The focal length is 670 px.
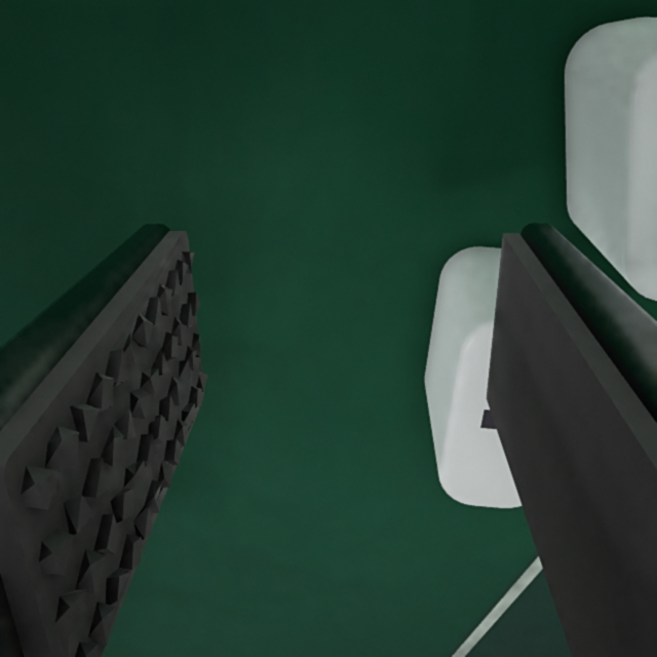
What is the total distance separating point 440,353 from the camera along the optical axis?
157mm

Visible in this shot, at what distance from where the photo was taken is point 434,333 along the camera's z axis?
0.556 feet

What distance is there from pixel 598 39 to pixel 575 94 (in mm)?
11

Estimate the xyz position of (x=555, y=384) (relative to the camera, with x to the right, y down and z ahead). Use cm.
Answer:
(2.1, 0.5, 6.1)

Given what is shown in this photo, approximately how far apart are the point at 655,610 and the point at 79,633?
42 mm

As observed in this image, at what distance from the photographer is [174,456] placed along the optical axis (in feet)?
0.251

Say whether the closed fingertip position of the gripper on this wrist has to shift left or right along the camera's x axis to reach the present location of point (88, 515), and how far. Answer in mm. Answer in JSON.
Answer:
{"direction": "left", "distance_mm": 21}

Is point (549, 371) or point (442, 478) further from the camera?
point (442, 478)

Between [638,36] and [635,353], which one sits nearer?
[635,353]

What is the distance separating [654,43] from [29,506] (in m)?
0.114

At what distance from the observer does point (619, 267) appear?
0.127m

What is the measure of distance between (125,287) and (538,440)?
4.4cm

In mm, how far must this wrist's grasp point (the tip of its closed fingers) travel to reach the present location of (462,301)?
60

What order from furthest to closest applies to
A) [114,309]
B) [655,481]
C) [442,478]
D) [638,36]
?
[442,478] > [638,36] > [114,309] > [655,481]

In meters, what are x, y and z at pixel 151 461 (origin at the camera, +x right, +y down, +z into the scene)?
(-0.019, 0.014, 0.071)

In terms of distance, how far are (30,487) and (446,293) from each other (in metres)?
0.125

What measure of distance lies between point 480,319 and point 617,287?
0.221ft

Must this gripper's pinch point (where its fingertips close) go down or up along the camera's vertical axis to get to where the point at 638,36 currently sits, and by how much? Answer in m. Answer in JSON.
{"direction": "up", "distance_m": 0.050}

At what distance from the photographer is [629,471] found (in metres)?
0.045

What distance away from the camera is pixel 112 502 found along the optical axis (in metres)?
0.059

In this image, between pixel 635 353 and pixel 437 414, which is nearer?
pixel 635 353

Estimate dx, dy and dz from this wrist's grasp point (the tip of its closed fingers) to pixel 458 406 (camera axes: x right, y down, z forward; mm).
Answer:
(24, 17, 47)

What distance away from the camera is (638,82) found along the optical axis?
0.108 metres

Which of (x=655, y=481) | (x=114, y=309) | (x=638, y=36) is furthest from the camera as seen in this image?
(x=638, y=36)

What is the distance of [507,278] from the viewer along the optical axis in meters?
0.081

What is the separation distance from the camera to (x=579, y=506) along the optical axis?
54mm

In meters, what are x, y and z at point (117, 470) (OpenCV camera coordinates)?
(-0.019, 0.013, 0.061)
